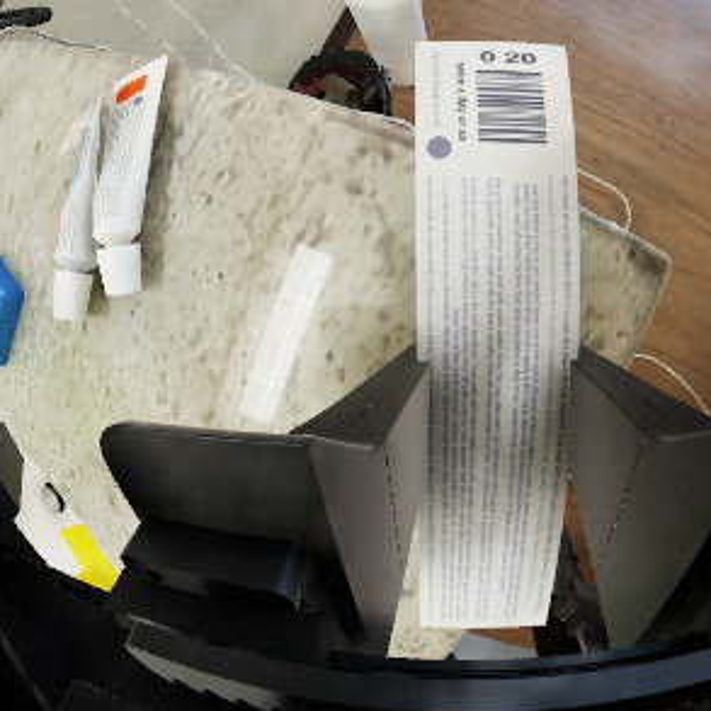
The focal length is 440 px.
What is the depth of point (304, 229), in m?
0.150
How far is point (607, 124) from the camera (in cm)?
91.9
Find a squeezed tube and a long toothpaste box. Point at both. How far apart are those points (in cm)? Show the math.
Squeezed tube: pixel (117, 188), depth ≈ 13.6 cm
Long toothpaste box: pixel (481, 105), depth ≈ 8.4 cm
Difference in the image plane ≈ 12.9 cm
Depth difference = 13.6 − 8.4 = 5.2 cm
Straight-line distance = √(difference in the image plane² + depth difference²) = √(12.9² + 5.2²) = 13.9 cm
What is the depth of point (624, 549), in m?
0.062
